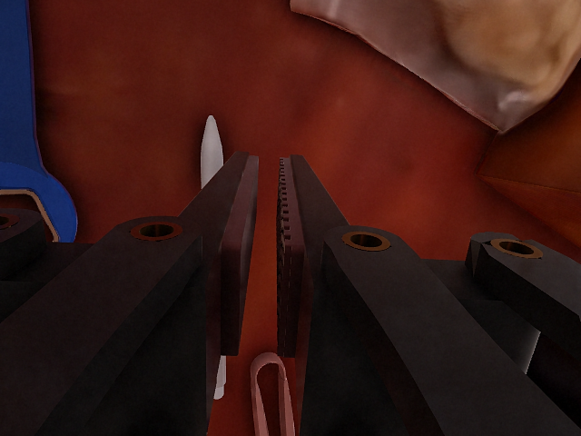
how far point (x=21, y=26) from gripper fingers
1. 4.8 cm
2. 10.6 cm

2. 10.6 cm

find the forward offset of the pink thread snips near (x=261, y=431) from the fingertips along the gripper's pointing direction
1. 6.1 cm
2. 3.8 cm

2. 3.8 cm

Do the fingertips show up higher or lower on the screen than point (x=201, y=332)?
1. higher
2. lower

1. higher

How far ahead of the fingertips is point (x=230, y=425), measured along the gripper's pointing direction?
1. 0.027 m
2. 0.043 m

2. 0.043 m

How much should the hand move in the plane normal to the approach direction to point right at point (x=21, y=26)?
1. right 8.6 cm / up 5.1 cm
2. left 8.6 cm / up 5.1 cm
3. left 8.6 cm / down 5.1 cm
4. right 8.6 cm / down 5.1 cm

2. left 8.6 cm / up 5.1 cm

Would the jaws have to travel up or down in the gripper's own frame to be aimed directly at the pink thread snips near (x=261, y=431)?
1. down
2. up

1. down

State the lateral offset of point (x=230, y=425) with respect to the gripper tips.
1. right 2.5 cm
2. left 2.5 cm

2. left 2.5 cm

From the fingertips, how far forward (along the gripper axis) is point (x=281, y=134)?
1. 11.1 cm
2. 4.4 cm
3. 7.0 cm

3. 7.0 cm

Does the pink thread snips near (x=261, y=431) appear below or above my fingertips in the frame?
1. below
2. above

1. below

